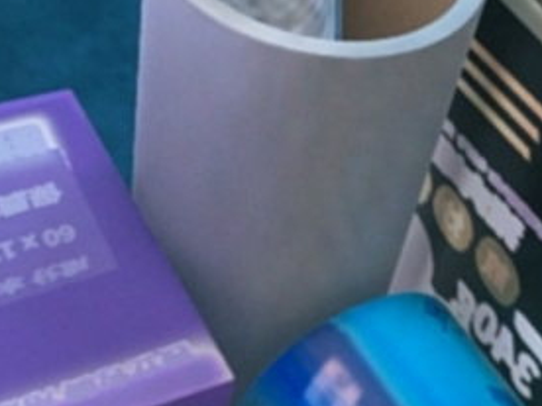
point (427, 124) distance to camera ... 17 cm
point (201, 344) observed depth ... 18 cm
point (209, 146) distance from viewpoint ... 17 cm
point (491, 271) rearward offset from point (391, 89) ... 4 cm
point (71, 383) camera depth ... 17 cm
